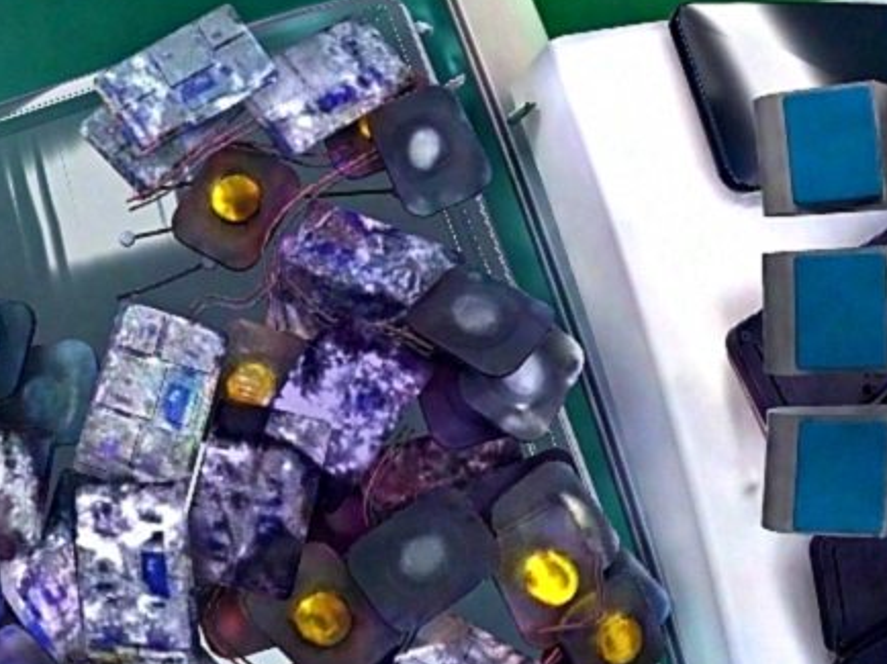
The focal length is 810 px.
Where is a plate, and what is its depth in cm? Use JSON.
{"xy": [229, 211], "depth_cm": 29.9}
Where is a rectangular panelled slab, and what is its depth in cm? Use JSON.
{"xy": [133, 403], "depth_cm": 26.8}
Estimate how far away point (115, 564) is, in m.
0.246
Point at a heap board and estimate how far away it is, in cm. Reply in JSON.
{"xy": [158, 620], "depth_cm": 24.2}
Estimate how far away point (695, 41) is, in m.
0.303
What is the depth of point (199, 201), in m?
0.301
